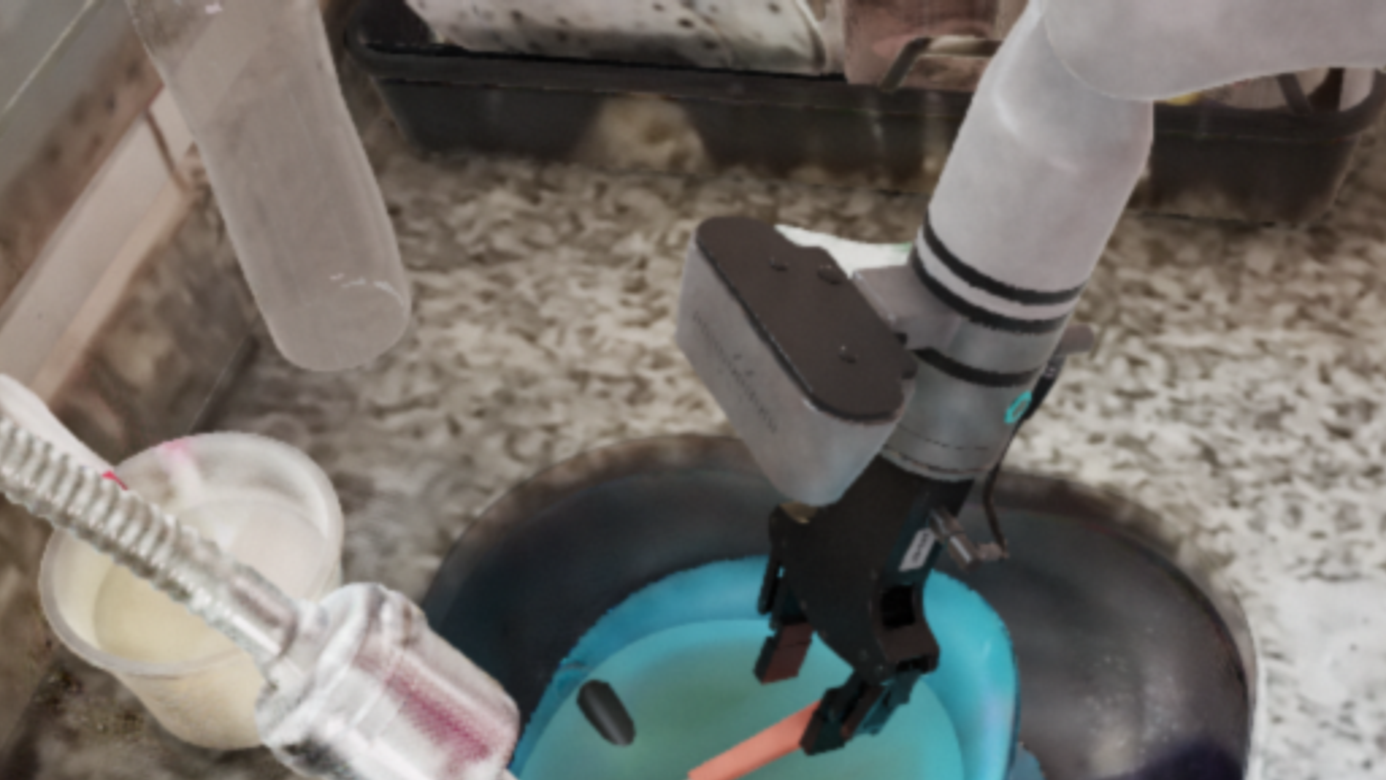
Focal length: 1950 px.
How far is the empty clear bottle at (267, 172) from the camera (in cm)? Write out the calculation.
Real size ~ 6.0 cm
Edge pixels: (217, 195), (357, 133)
Apparent size = sqrt((357 - 217)**2 + (195 - 133)**2) = 153 px
Depth = focal length * real size / apparent size = 1950 * 6.0 / 153 = 76.5 cm
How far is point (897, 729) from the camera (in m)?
0.801
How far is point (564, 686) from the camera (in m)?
0.844
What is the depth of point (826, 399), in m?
0.561
